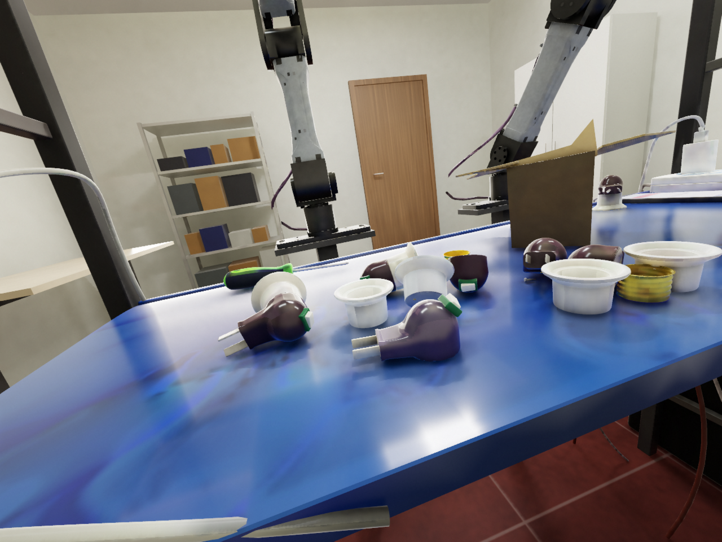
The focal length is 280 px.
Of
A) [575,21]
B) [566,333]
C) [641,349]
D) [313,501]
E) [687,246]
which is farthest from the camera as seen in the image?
[575,21]

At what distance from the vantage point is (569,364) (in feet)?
0.49

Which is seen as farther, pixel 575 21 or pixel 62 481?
pixel 575 21

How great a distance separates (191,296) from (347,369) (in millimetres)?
334

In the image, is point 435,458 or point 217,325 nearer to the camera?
point 435,458

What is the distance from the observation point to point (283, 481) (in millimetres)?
112

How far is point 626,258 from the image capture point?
27.8 cm

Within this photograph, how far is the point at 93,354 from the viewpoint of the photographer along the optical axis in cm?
26.0

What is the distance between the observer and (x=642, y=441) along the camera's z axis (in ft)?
2.79

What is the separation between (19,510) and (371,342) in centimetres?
17.2

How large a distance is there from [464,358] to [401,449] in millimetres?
71

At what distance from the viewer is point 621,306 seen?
0.20 meters

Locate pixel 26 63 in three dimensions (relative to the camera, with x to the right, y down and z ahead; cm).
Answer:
(-38.1, -23.6, 32.3)

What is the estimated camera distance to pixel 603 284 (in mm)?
178

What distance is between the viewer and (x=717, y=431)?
0.72m

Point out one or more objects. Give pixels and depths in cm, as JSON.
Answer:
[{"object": "brown cardboard box", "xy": [541, 187], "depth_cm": 33.0}, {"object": "plug-in electrical fixture", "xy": [273, 291], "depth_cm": 23.2}, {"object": "gold ribbed cylinder", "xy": [651, 282], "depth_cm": 18.7}, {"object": "white socket cup", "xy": [591, 285], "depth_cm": 18.1}]

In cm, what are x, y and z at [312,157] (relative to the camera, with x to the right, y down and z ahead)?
(-9.3, -21.5, 54.0)

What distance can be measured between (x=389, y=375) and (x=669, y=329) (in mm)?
163
